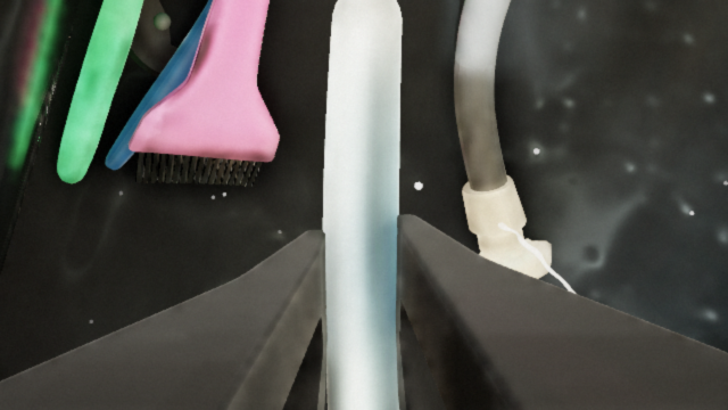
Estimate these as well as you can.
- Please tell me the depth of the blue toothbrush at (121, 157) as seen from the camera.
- The camera is 30.6 centimetres from the blue toothbrush at (121, 157).
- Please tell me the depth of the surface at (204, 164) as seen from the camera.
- The camera is 32.1 centimetres from the surface at (204, 164).
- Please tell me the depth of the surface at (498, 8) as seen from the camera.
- The camera is 26.5 centimetres from the surface at (498, 8).
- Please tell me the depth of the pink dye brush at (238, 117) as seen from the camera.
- The camera is 30.7 centimetres from the pink dye brush at (238, 117).
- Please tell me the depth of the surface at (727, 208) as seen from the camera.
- The camera is 30.5 centimetres from the surface at (727, 208).
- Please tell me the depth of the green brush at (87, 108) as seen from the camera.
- The camera is 29.0 centimetres from the green brush at (87, 108).
